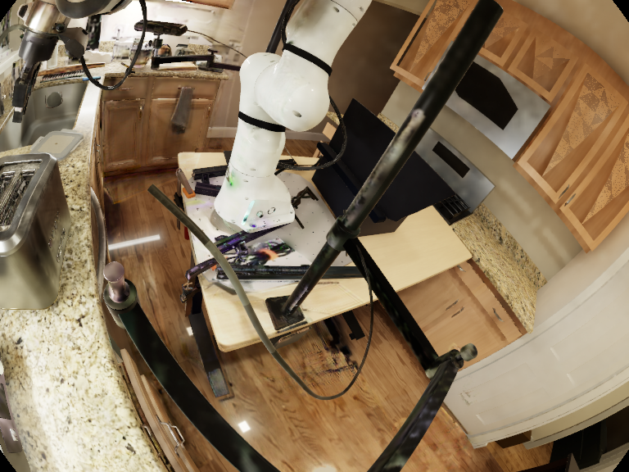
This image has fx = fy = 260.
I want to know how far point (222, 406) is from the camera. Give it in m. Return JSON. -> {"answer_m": 1.06}
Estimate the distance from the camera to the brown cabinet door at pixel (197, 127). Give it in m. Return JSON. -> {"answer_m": 1.80}
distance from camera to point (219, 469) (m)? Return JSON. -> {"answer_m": 0.82}
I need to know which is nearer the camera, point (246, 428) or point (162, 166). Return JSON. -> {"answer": "point (246, 428)"}
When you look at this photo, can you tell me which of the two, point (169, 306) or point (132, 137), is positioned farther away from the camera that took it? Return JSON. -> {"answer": "point (132, 137)"}
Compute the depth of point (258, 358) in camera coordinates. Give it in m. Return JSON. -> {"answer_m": 1.32}
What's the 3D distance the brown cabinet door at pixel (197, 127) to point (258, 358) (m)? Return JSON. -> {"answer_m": 1.72}
